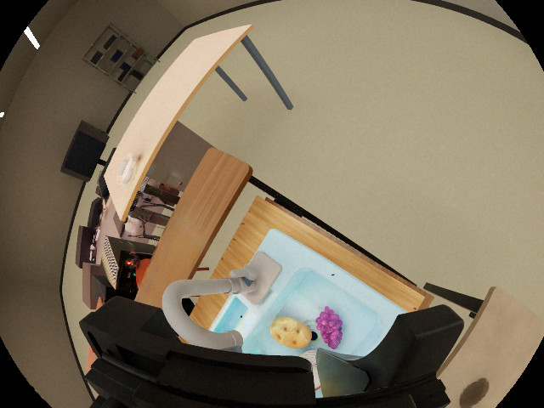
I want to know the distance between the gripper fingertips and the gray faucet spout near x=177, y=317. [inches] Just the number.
3.4
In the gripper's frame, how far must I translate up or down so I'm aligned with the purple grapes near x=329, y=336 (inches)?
4.6 down
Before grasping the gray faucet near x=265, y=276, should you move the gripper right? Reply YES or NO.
NO
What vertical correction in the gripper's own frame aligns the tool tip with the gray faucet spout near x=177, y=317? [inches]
0.5 up
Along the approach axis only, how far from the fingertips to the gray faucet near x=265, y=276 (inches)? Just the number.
6.8
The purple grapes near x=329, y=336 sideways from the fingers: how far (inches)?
3.0 to the right
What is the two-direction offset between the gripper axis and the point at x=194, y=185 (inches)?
7.5 to the left / 3.8 up
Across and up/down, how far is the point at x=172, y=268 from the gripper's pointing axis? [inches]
9.1 to the left / 2.8 down
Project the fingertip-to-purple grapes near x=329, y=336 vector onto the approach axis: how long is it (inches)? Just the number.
5.0
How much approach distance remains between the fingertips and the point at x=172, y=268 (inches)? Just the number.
9.7
